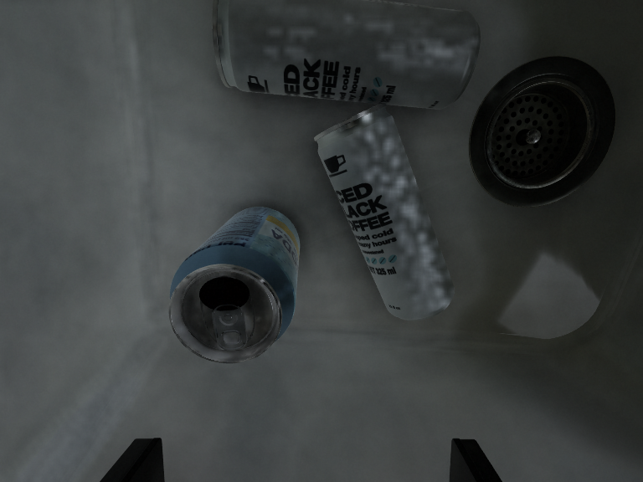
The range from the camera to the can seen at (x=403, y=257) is 0.207 m.
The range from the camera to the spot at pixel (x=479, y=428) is 0.202 m.
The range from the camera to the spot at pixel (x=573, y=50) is 0.224 m.
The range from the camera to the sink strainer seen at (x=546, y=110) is 0.257 m.
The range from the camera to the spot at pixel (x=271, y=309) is 0.148 m.
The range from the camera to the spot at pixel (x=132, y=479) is 0.075 m.
